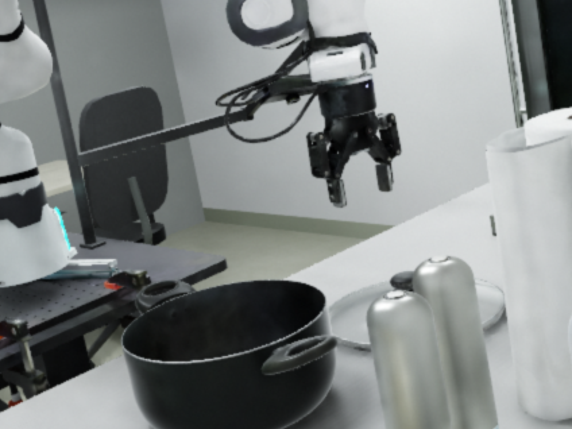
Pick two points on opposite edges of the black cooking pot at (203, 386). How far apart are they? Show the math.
Physical size ~ 23.4 cm
Edge pixels: (125, 363), (335, 360)
Size in pixels = sqrt((335 - 125)**2 + (363 - 360)**2) = 210 px
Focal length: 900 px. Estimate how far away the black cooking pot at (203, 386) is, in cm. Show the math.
Depth = focal length * physical size / size in pixels = 900 * 23.4 / 210 = 100.3 cm
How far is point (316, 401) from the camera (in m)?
0.98
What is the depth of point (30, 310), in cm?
140.3
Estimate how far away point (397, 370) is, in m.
0.67
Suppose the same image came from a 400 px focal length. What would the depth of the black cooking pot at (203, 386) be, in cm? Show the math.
Depth = focal length * physical size / size in pixels = 400 * 23.4 / 210 = 44.6 cm
